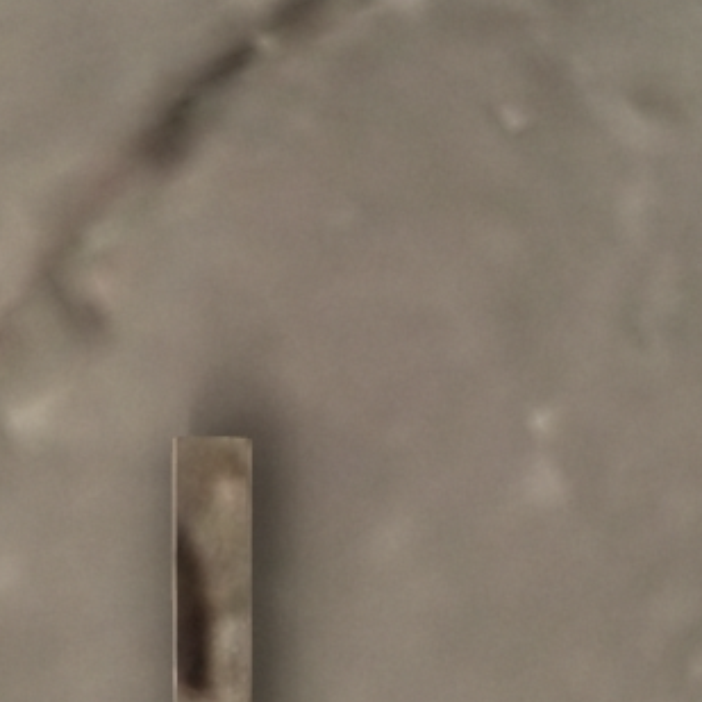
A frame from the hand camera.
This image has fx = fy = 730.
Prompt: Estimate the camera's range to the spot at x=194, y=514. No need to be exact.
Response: 0.09m from the camera.

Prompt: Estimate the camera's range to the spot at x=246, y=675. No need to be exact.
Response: 0.09m from the camera.

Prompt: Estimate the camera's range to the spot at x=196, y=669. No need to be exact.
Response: 0.09m from the camera.

